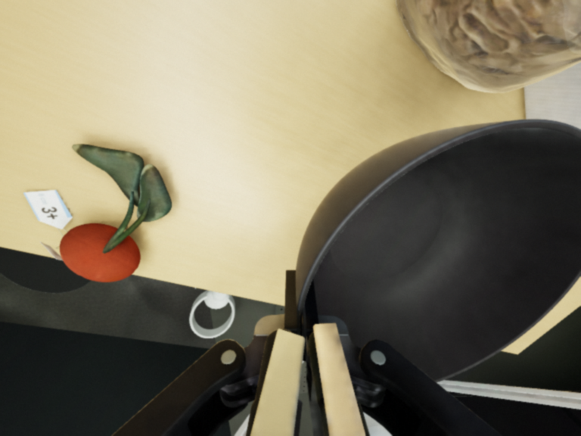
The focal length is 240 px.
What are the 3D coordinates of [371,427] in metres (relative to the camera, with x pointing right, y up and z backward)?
(0.148, -0.381, -0.430)

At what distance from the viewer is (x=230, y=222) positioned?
0.346 metres

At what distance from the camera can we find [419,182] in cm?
16.4

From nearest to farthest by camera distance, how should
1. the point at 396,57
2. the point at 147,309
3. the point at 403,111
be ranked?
the point at 396,57, the point at 403,111, the point at 147,309

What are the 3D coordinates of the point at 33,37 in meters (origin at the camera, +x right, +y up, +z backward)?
(-0.242, 0.170, -0.222)

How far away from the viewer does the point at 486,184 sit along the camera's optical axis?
0.157m

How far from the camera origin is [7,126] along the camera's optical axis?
0.823 feet

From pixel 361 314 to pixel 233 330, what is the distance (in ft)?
1.652

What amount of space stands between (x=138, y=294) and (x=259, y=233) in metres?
1.636

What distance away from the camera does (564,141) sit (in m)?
0.099

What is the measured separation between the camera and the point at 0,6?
210mm

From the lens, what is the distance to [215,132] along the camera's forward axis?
285mm

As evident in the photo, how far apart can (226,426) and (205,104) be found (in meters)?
2.001

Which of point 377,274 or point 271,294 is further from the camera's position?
point 271,294

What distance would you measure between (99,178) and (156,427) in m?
0.317

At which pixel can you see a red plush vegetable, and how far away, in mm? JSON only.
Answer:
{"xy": [104, 245], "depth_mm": 278}

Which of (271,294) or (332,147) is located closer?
(332,147)

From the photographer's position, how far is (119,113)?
0.858ft
